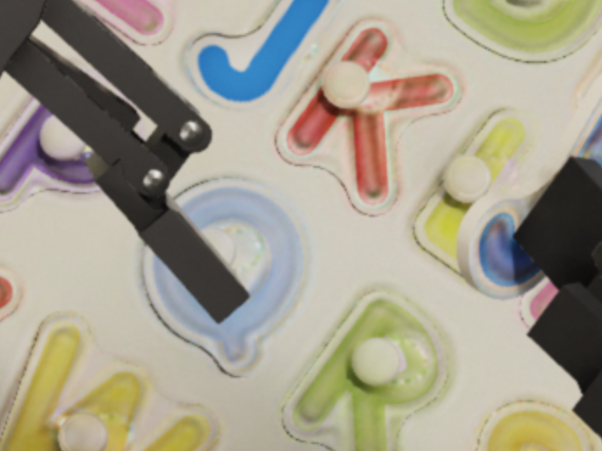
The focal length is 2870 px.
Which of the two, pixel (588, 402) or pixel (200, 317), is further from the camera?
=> Pixel (200, 317)
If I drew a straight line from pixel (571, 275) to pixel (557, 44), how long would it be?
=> 0.302 m
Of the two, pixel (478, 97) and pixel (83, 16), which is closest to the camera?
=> Pixel (83, 16)
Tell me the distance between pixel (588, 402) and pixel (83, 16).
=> 0.111 m
